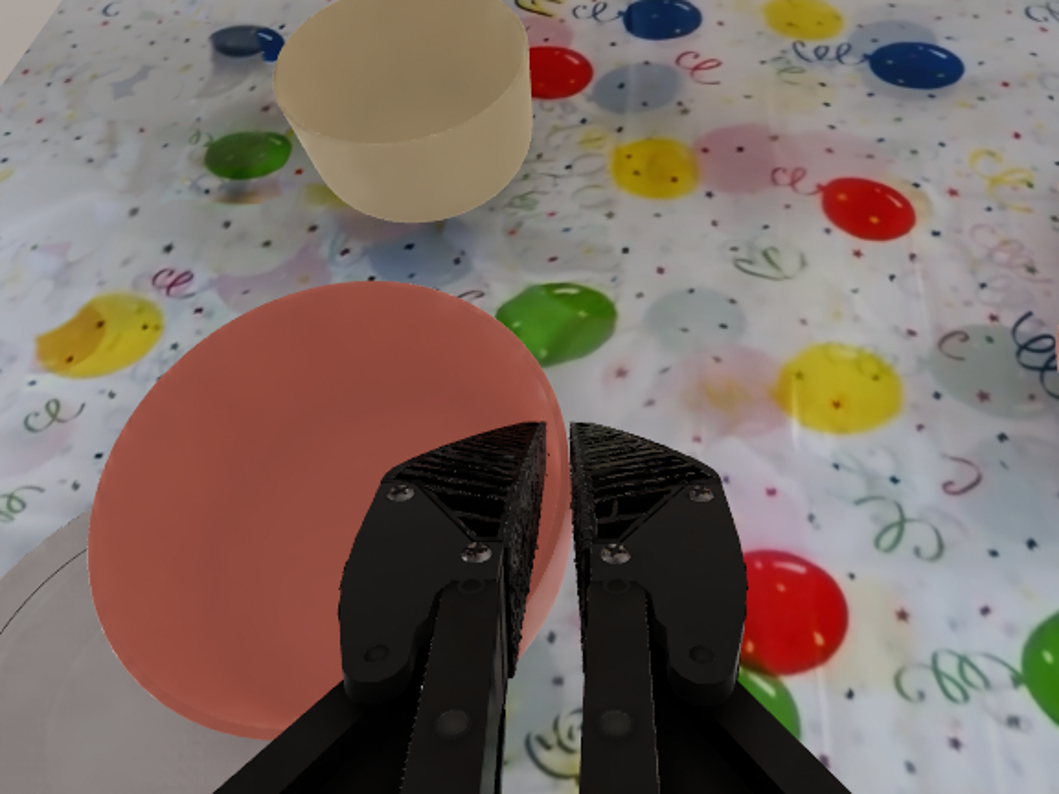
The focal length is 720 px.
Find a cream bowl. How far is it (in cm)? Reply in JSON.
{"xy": [398, 118], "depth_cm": 36.0}
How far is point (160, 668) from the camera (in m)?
0.15
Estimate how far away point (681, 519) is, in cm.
12.0
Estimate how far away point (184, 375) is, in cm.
18.0
